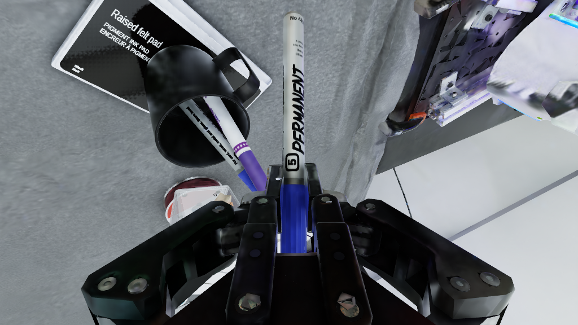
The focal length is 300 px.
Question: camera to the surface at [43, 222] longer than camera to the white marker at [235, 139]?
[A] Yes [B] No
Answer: [A] Yes

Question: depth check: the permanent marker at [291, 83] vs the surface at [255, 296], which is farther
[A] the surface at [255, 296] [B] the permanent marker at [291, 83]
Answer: [B] the permanent marker at [291, 83]

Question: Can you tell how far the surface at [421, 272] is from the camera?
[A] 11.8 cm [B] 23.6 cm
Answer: [A] 11.8 cm

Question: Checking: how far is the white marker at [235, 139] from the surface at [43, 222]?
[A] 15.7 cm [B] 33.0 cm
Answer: [B] 33.0 cm

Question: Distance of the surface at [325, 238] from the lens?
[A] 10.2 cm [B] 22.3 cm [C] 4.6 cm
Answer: [A] 10.2 cm

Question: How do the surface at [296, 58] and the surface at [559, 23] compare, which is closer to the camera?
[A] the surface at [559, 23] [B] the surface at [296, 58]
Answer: [B] the surface at [296, 58]

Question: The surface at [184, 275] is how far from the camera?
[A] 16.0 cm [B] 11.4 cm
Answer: [B] 11.4 cm

